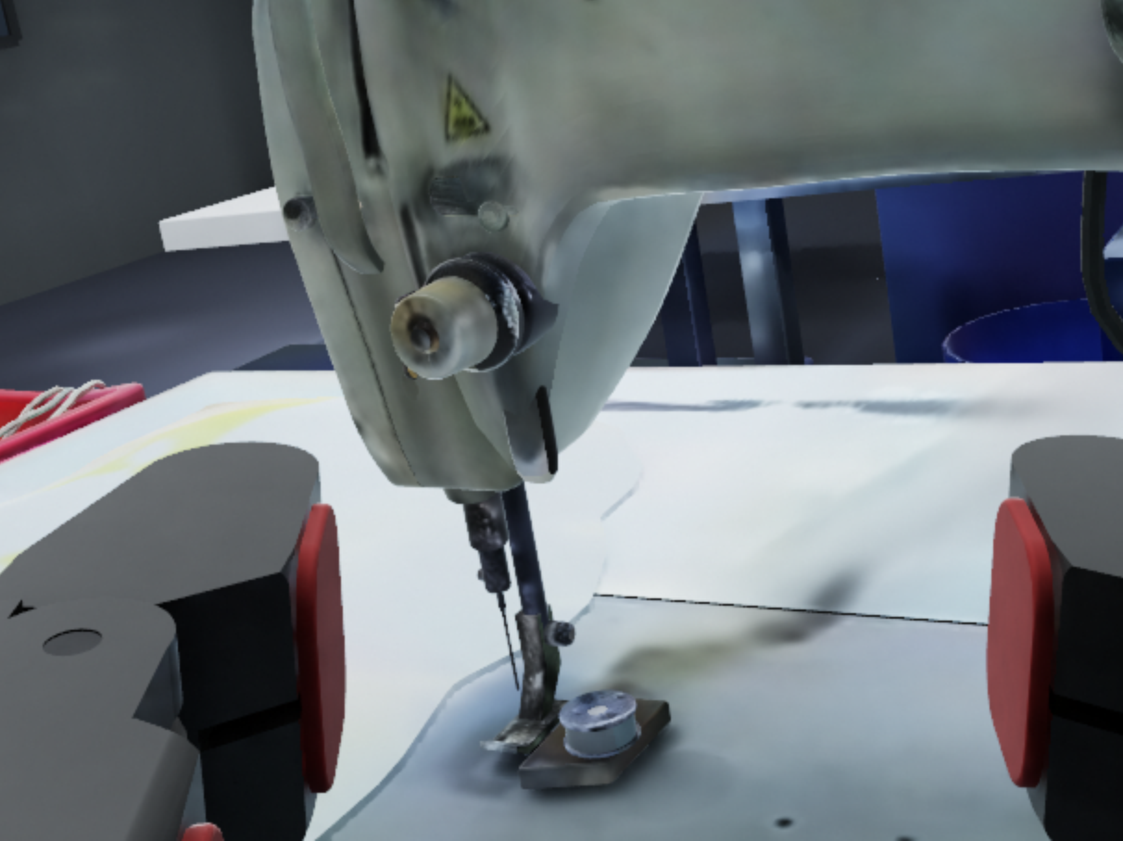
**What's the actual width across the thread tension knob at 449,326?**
Just about 2.3 cm.

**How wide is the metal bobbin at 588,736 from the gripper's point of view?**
1.9 cm or so.

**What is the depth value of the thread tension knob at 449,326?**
It's about 30.8 cm away.

